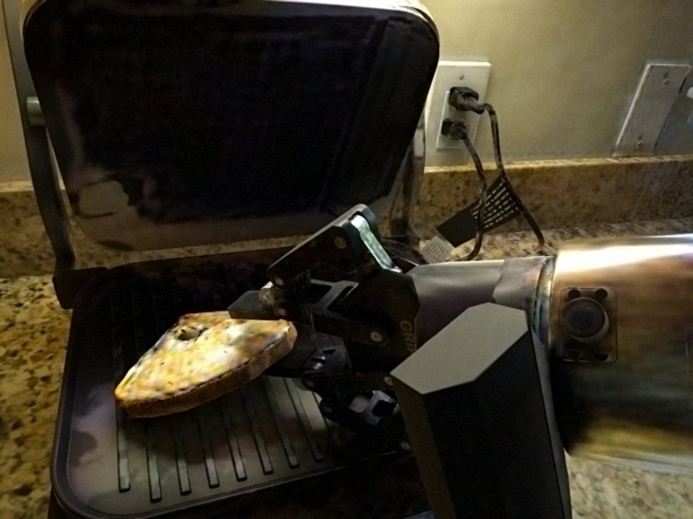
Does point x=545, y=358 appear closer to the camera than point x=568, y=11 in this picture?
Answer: yes
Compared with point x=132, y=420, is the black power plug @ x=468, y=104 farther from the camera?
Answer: yes
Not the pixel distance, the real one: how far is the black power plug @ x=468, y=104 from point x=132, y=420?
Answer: roughly 44.7 cm
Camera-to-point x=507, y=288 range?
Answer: roughly 19.8 cm
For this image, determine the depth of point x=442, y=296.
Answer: roughly 21.0 cm
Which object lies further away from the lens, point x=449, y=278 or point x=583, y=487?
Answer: point x=583, y=487
